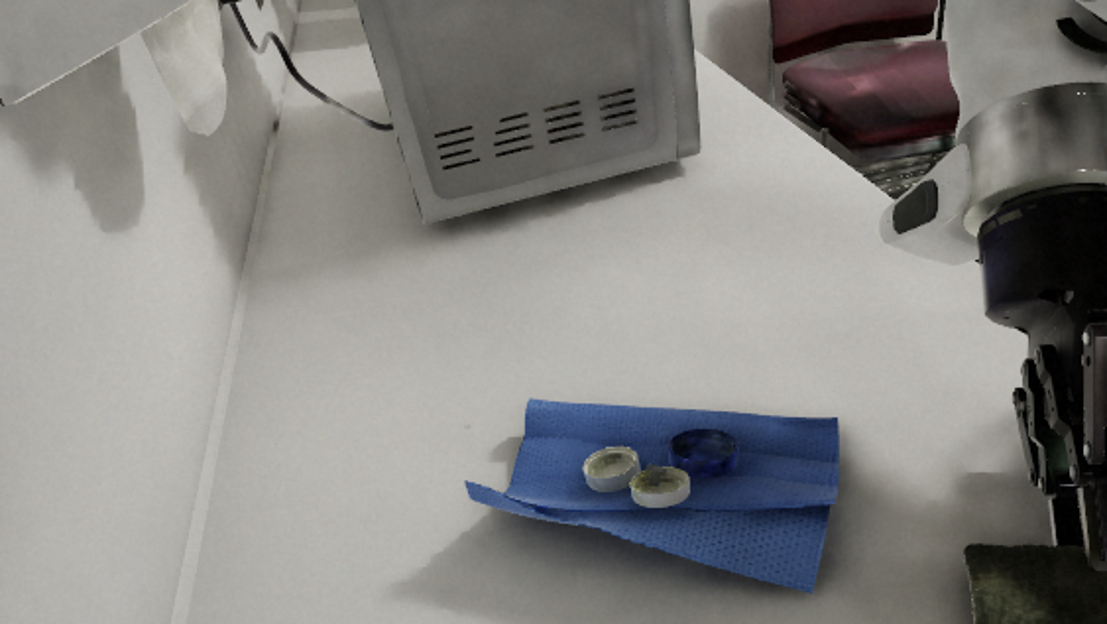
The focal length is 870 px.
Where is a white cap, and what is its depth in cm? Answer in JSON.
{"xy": [604, 465], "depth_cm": 51.0}
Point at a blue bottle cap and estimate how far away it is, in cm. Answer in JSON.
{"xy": [718, 461], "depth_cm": 47.9}
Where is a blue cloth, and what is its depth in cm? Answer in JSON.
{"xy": [757, 538], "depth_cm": 43.9}
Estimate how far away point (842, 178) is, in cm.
81.0
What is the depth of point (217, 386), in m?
0.65
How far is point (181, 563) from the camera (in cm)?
50.7
